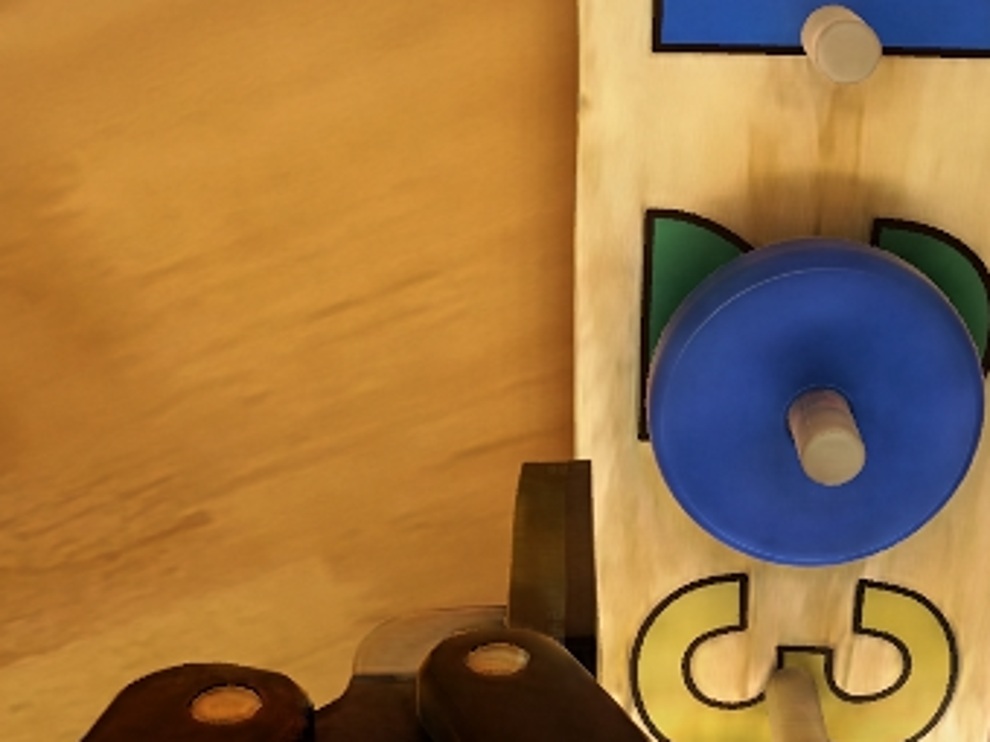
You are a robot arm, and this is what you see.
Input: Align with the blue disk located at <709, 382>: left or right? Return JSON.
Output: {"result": "left"}
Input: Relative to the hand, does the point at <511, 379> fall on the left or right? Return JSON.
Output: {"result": "left"}
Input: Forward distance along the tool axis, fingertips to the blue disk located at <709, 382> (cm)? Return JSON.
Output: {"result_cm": 2.2}
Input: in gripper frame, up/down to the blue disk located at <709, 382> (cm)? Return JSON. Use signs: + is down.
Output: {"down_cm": -0.9}
